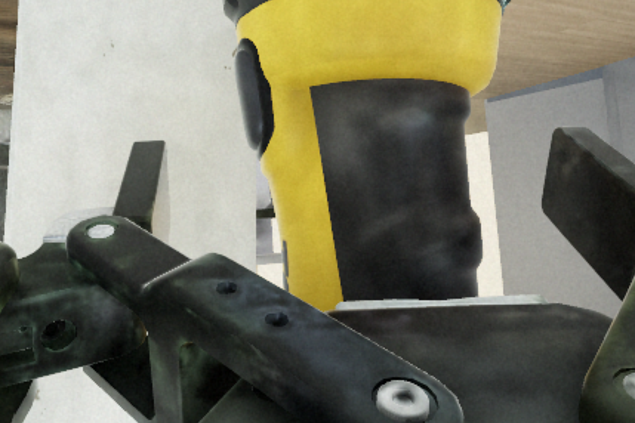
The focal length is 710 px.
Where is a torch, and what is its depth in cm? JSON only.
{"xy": [342, 28], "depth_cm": 14.0}
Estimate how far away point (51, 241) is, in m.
0.122
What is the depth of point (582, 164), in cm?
14.4
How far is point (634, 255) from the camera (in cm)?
12.7
